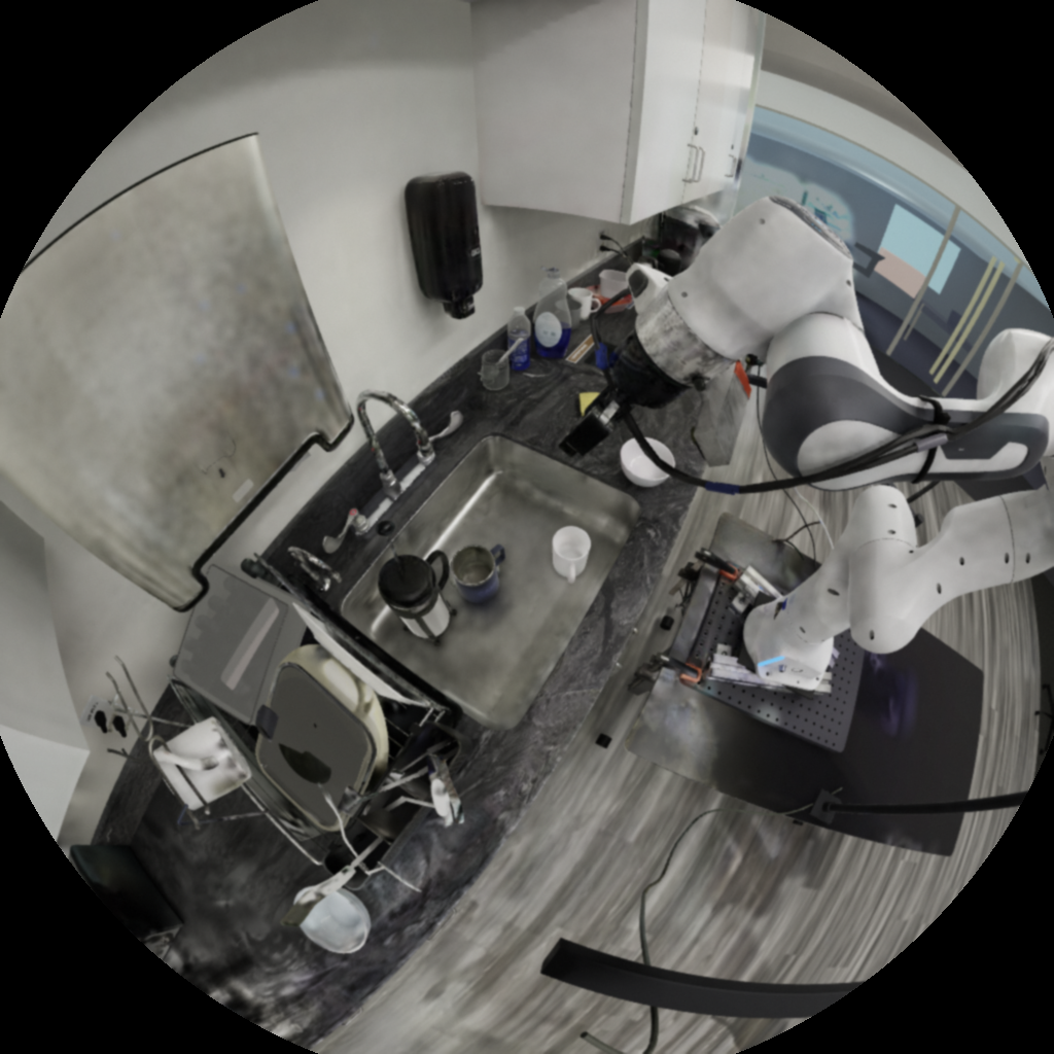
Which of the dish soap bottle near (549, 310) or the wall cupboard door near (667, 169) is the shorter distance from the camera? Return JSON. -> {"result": "wall cupboard door"}
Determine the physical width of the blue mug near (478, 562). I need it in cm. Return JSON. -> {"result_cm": 9.3}
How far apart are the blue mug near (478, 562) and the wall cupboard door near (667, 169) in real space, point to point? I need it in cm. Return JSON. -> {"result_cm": 96.7}
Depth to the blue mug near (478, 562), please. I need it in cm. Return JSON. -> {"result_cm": 83.6}
